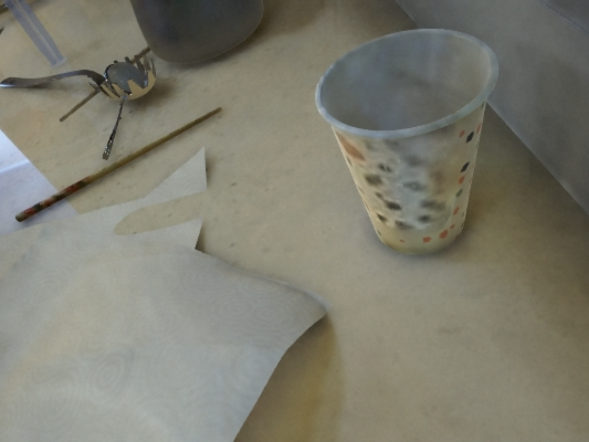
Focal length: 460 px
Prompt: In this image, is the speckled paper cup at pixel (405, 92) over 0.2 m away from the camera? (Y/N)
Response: Y

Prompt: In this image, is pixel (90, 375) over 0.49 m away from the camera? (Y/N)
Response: N

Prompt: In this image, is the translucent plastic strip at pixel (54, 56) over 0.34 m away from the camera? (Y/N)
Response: Y

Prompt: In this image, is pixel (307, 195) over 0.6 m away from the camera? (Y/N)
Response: N

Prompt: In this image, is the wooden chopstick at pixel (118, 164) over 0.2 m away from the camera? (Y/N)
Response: Y

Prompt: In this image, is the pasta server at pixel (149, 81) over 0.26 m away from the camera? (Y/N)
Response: Y

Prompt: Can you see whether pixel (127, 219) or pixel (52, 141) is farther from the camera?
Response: Pixel (52, 141)

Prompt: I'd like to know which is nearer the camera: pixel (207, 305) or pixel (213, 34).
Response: Pixel (207, 305)

